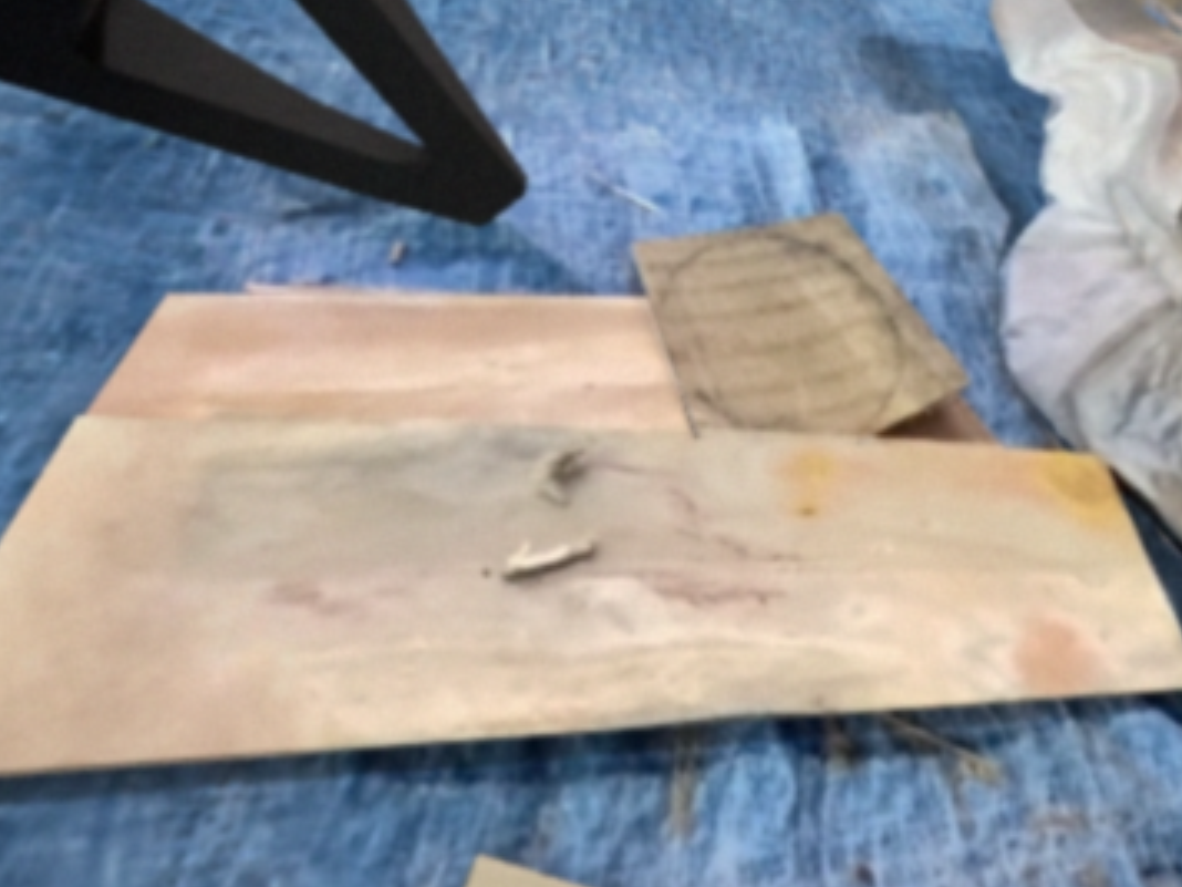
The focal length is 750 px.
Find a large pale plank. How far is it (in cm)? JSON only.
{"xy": [117, 649], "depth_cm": 28.9}
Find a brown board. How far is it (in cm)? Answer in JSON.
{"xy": [785, 303], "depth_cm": 52.1}
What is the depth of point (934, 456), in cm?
46.2
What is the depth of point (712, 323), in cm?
49.2
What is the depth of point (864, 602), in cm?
39.4
